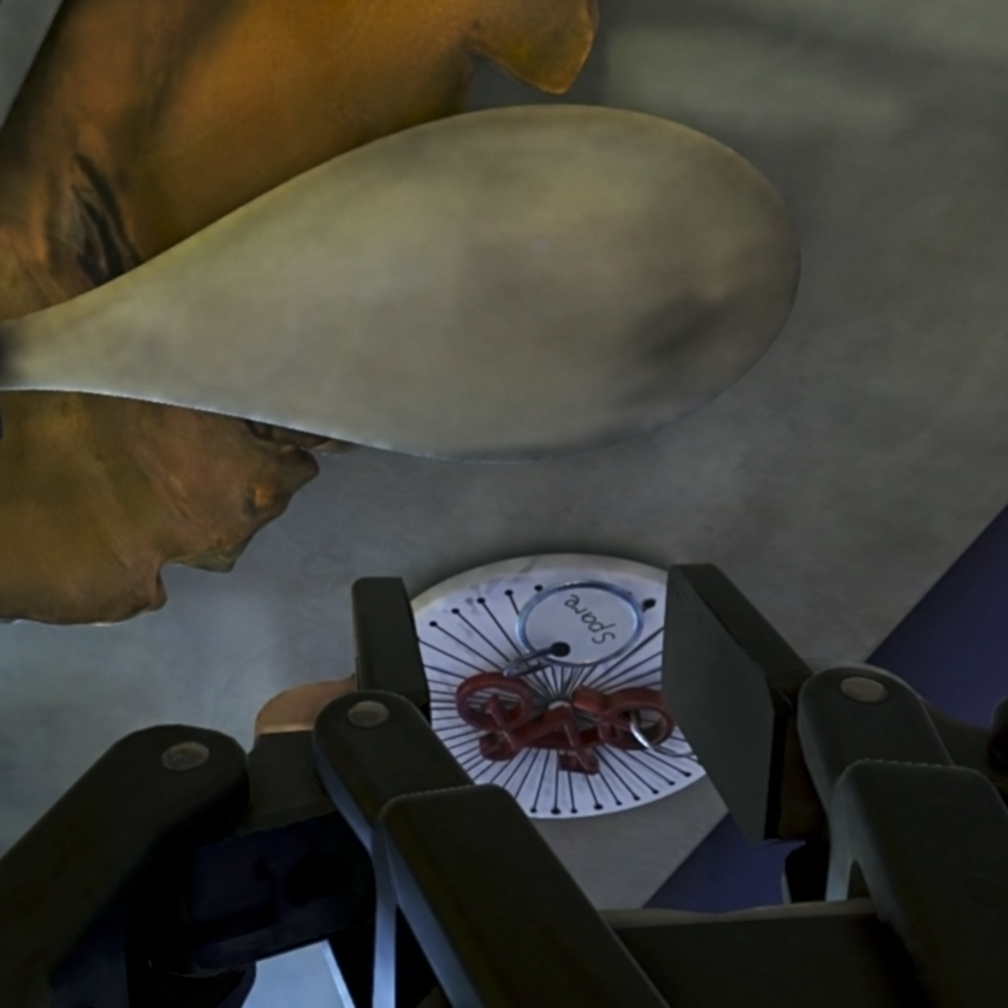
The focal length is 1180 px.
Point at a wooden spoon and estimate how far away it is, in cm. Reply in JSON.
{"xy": [517, 353], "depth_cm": 18.9}
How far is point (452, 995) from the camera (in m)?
0.08
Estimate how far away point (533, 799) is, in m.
0.34
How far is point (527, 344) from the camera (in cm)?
18.9
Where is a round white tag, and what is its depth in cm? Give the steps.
Pixel: (581, 606)
Edges: (516, 632), (643, 614)
Apparent span = sqrt((643 - 516)**2 + (632 - 614)**2) = 128 px
True span ~ 3.1 cm
Distance from the camera = focal length * true span / apparent span = 1180 * 3.1 / 128 = 28.6 cm
